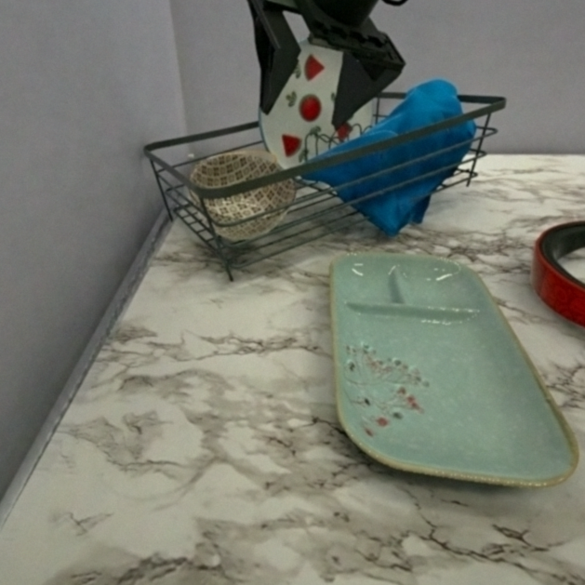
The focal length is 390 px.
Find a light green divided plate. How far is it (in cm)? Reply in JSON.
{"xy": [402, 333], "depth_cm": 32.3}
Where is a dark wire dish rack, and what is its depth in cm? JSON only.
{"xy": [217, 193], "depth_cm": 32.7}
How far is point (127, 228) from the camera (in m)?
0.481
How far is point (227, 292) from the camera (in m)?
0.394
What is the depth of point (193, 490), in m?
0.235
